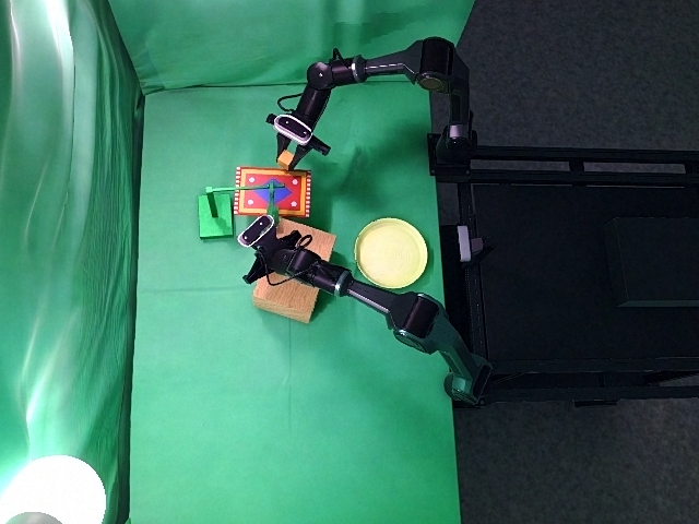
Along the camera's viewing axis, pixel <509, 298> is 1.74m out.
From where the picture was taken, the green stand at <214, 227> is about 1.62m away.
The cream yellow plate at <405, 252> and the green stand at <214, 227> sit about 0.48m from each other.
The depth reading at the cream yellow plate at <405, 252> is 1.67m.
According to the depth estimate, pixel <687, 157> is 1.90m from the camera.
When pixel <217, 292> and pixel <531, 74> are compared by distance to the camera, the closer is pixel <217, 292>.
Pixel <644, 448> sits 2.36m from the camera.
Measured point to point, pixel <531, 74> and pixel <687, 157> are 1.02m apart.
